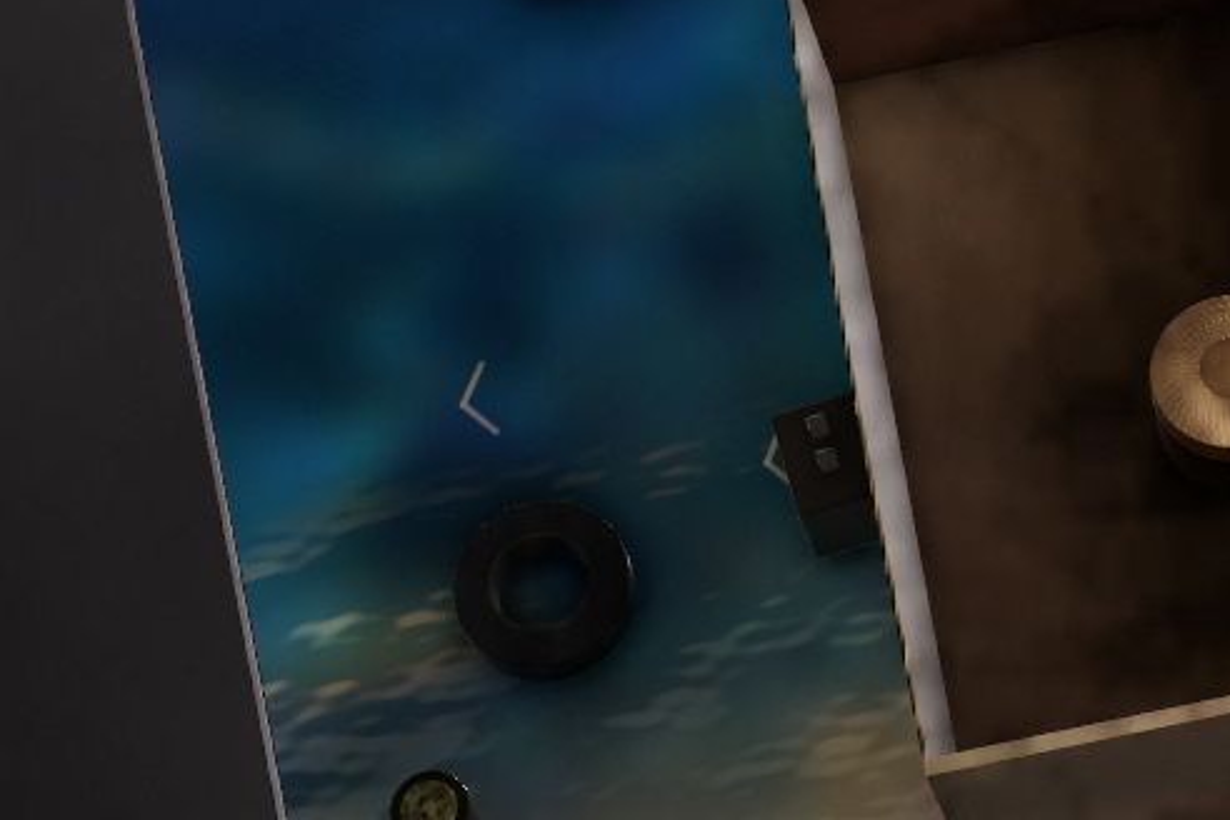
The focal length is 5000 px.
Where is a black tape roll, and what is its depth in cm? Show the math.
Pixel: (601, 601)
Opposite edges: (504, 510), (584, 671)
Size in the image = sqrt((584 - 504)**2 + (671 - 510)**2) = 180 px
Real size ~ 6.1 cm
Depth = focal length * real size / size in the image = 5000 * 6.1 / 180 = 169.4 cm
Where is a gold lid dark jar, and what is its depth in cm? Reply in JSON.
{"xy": [1201, 468], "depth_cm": 162.4}
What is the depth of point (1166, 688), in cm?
161.1
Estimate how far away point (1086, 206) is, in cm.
169.0
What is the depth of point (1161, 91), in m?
1.706
